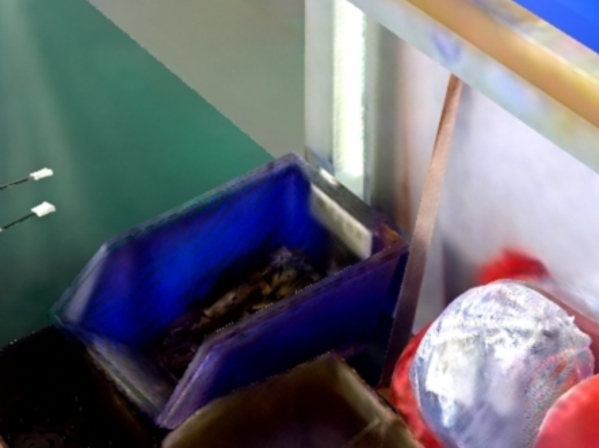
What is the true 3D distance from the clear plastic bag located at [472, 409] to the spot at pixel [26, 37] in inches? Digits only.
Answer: 25.6
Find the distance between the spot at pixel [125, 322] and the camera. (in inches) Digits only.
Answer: 40.2
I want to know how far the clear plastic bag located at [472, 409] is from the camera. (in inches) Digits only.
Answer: 33.5
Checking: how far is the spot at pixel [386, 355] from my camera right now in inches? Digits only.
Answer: 39.1
